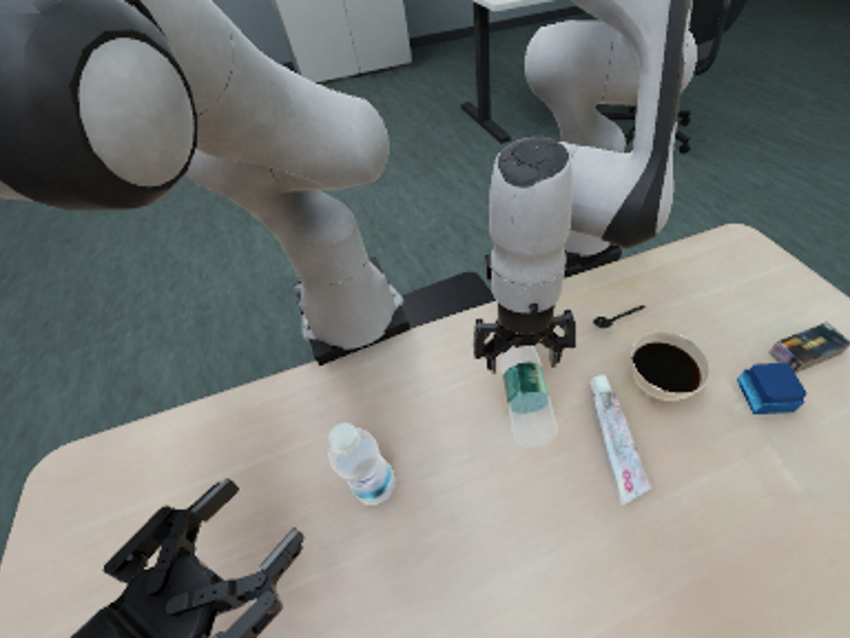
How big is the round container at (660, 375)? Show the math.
Actual size ≈ 11.8 cm
Edges: (630, 366), (709, 366)
Size in the image = 709 − 630 = 79 px
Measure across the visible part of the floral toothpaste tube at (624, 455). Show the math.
Actual size ≈ 15.0 cm
Edges: (608, 390), (635, 495)
Size in the image = √((635 − 608)² + (495 − 390)²) = 108 px
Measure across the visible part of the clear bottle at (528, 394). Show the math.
Actual size ≈ 6.3 cm
Edges: (507, 400), (548, 390)
Size in the image = √((548 − 507)² + (400 − 390)²) = 42 px
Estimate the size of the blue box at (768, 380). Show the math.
Actual size ≈ 7.9 cm
Edges: (760, 363), (784, 411)
Size in the image = √((784 − 760)² + (411 − 363)²) = 54 px
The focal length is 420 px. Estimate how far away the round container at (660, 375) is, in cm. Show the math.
Distance = focal length × actual size / size in the image = 420 × 11.8 / 79 = 62.7 cm
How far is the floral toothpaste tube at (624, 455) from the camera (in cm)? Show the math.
Distance = focal length × actual size / size in the image = 420 × 15.0 / 108 = 58.3 cm
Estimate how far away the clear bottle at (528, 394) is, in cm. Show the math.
Distance = focal length × actual size / size in the image = 420 × 6.3 / 42 = 63.0 cm
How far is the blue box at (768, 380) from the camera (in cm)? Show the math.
Distance = focal length × actual size / size in the image = 420 × 7.9 / 54 = 61.4 cm
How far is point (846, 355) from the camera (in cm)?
70.8
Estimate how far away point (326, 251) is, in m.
0.584
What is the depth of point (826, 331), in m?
0.705
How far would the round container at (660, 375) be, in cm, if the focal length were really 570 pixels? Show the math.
Distance = focal length × actual size / size in the image = 570 × 11.8 / 79 = 85.1 cm
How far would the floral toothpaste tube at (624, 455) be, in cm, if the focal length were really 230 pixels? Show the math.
Distance = focal length × actual size / size in the image = 230 × 15.0 / 108 = 31.9 cm
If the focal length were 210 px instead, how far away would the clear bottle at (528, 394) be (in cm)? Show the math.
Distance = focal length × actual size / size in the image = 210 × 6.3 / 42 = 31.5 cm
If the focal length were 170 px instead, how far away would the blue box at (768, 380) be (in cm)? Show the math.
Distance = focal length × actual size / size in the image = 170 × 7.9 / 54 = 24.9 cm
